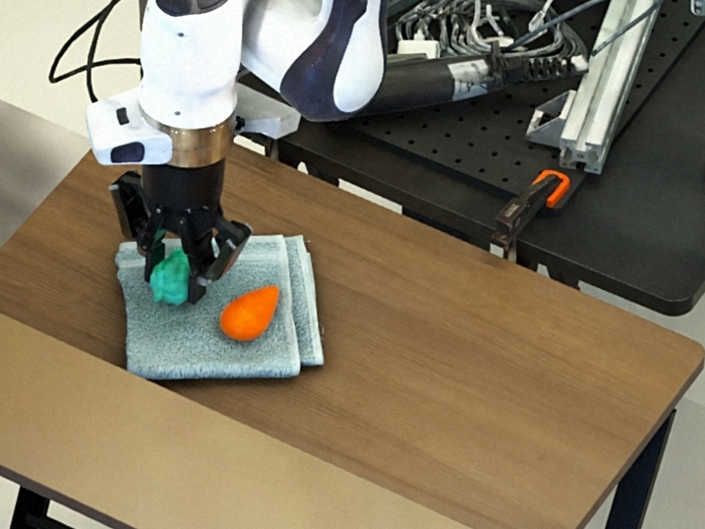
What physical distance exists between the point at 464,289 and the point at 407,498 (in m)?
0.262

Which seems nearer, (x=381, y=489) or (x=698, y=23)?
(x=381, y=489)

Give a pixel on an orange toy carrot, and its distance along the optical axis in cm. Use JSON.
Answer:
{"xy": [254, 307], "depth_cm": 442.5}

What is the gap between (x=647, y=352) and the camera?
4.446 meters

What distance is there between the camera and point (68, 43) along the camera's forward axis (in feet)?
14.475

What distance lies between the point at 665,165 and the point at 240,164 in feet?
1.325

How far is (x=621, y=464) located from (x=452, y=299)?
25.2cm

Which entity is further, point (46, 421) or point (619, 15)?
point (619, 15)

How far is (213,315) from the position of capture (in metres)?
4.456

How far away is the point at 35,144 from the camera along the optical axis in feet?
18.446

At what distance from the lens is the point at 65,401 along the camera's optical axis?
422.9 centimetres

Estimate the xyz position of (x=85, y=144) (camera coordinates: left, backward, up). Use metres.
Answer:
(0.310, -5.623, 0.140)

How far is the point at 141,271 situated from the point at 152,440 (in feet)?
1.068

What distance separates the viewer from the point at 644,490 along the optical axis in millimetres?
4451

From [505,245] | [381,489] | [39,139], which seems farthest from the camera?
[39,139]

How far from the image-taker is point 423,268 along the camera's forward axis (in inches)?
177.89

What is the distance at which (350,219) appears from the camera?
14.969 feet

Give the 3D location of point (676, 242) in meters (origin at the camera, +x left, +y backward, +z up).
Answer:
(-0.304, -4.534, 0.021)
